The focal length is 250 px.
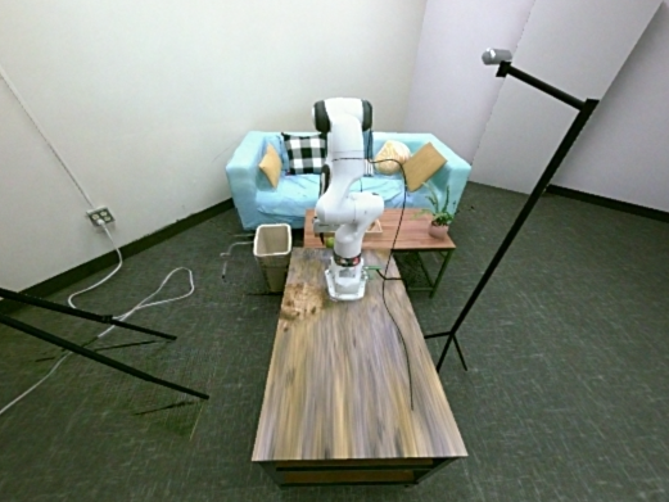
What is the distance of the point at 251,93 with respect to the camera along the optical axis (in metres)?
2.294

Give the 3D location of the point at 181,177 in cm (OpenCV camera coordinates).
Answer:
(-127.5, -62.7, 210.9)

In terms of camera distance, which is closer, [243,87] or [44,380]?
[44,380]

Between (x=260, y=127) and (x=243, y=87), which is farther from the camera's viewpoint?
(x=260, y=127)

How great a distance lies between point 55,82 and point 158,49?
616 millimetres

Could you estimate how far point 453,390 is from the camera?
1.300 meters

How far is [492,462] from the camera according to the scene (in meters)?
1.079

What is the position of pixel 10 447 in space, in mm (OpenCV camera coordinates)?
(-1384, 836, 1113)

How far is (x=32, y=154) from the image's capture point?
4.673ft

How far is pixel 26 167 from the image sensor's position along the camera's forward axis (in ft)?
4.675

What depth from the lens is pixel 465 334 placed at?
1555 mm

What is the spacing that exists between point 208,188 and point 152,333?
1425 mm

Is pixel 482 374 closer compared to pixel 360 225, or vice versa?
pixel 360 225

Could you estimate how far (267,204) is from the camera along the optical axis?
192.3cm

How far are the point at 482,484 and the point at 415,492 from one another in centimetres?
28.9

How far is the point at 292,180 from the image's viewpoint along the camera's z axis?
6.909ft

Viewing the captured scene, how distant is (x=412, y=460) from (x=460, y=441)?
19.8 cm

